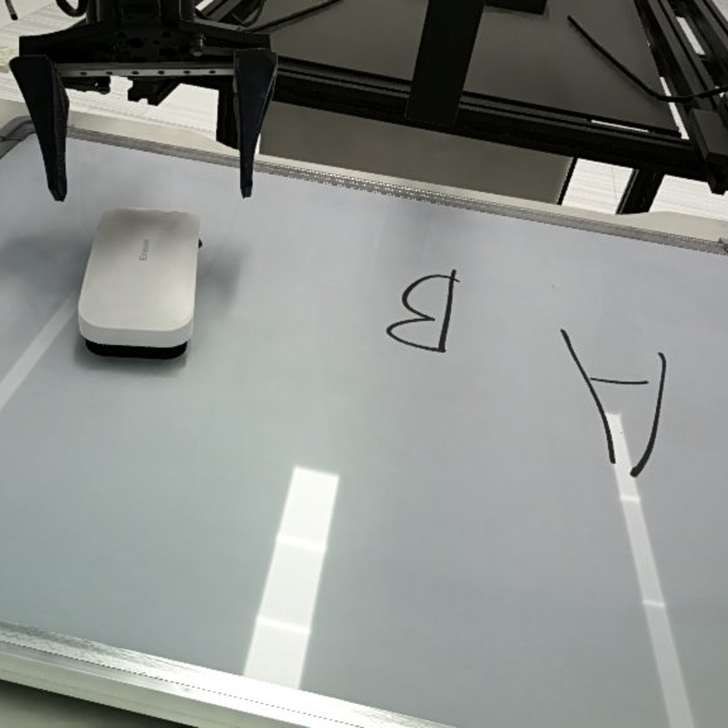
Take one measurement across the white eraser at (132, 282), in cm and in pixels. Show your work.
Real span ≈ 6.0 cm
Opposite edges: (83, 279), (195, 287)
Span in the image = √((195 - 83)² + (287 - 279)²) = 112 px
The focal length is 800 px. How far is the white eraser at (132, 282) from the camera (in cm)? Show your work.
Distance from the camera = focal length · real span / span in the image = 800 · 6.0 / 112 = 42.9 cm
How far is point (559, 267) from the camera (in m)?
0.543
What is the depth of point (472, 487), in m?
0.375
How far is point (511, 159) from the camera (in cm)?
101.4
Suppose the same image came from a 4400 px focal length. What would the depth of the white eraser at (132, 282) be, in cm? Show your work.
Distance from the camera = focal length · real span / span in the image = 4400 · 6.0 / 112 = 235.7 cm
